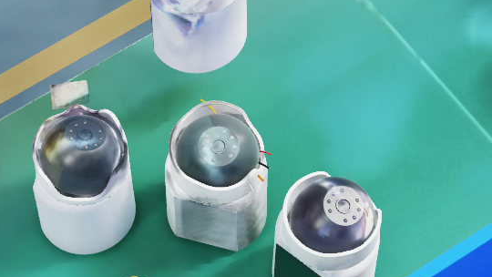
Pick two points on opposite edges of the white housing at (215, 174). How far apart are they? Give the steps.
Physical span ≈ 9.1 cm
Endpoints: (165, 171), (266, 178)
Span in pixels = √((266 - 165)² + (178 - 171)²) = 101 px
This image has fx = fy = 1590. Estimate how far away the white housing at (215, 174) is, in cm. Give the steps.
Depth = focal length · physical span / span in pixels = 1590 · 9.1 / 101 = 143.3 cm
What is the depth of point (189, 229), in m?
1.460
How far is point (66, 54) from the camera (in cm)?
247.8
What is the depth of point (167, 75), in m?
1.569
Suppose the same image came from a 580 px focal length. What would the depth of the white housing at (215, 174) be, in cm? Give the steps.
Depth = focal length · physical span / span in pixels = 580 · 9.1 / 101 = 52.3 cm
